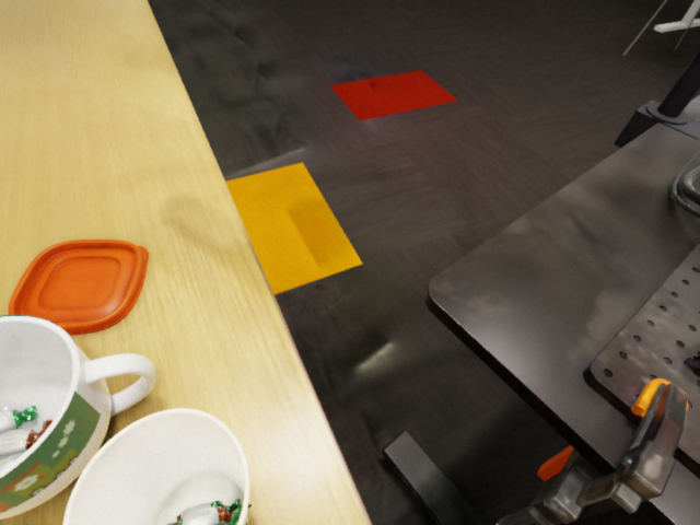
point-to-point distance the wrapped mint at (11, 421)–the red lid at (112, 279) (cm): 15
nearer item, the wrapped mint at (11, 421) vs the red lid at (112, 279): wrapped mint
nearest pick (pixel (151, 313), pixel (327, 492)): pixel (327, 492)
